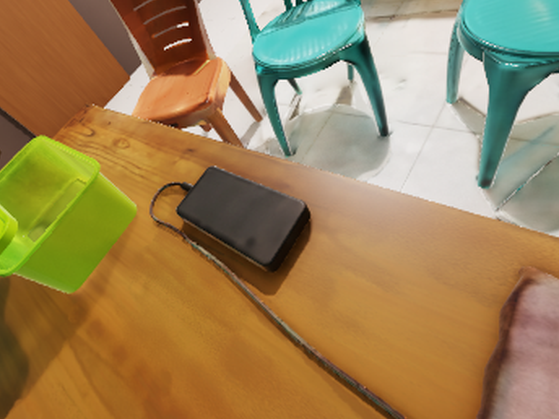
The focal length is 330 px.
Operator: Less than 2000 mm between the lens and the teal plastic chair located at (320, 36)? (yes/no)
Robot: Yes.
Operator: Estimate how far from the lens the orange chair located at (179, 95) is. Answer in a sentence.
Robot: The range from the camera to the orange chair located at (179, 95) is 1172 mm.
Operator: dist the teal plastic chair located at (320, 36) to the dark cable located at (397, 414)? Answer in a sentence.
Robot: The straight-line distance between the teal plastic chair located at (320, 36) and the dark cable located at (397, 414) is 1088 mm.
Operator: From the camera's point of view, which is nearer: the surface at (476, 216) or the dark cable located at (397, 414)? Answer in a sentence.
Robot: Of the surface at (476, 216) and the dark cable located at (397, 414), the shallower in depth is the dark cable located at (397, 414).
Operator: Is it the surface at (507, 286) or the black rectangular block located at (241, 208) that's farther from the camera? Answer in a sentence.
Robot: Comparing the surface at (507, 286) with the black rectangular block located at (241, 208), the object at greater depth is the black rectangular block located at (241, 208).
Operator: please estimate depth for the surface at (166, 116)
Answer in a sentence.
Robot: The depth of the surface at (166, 116) is 1126 mm.
